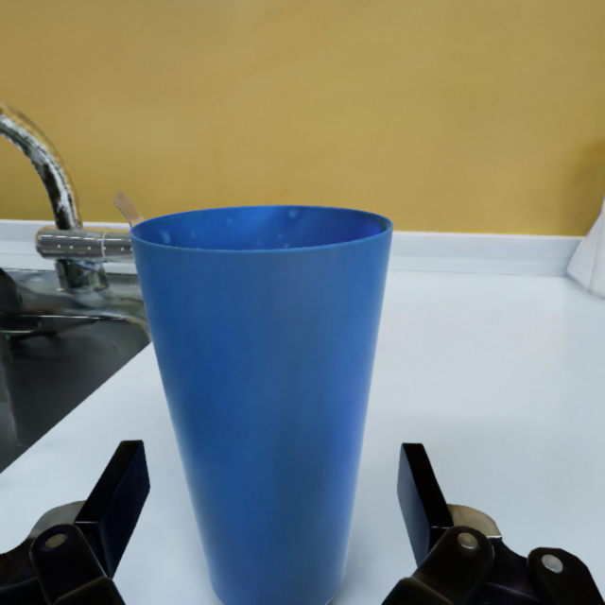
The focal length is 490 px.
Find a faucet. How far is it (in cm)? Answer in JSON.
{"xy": [85, 252], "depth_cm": 59.8}
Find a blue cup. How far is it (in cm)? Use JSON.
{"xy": [277, 427], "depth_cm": 14.8}
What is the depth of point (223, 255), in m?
0.126
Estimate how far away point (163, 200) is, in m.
0.721
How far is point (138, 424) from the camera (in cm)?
31.5
